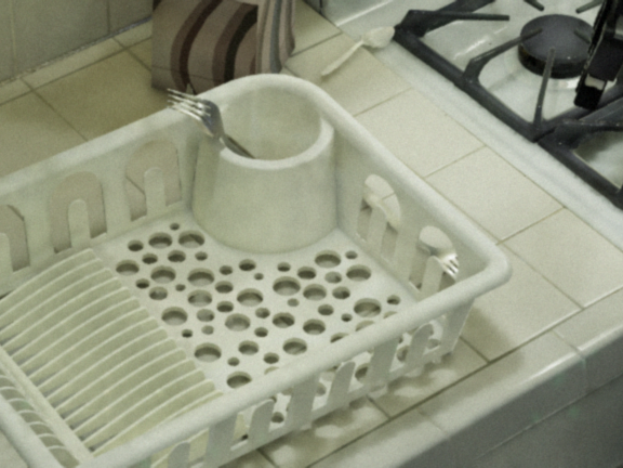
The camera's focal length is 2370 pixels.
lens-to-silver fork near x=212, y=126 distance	207 cm.
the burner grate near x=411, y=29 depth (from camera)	242 cm.
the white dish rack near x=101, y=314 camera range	205 cm.
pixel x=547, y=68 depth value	234 cm.
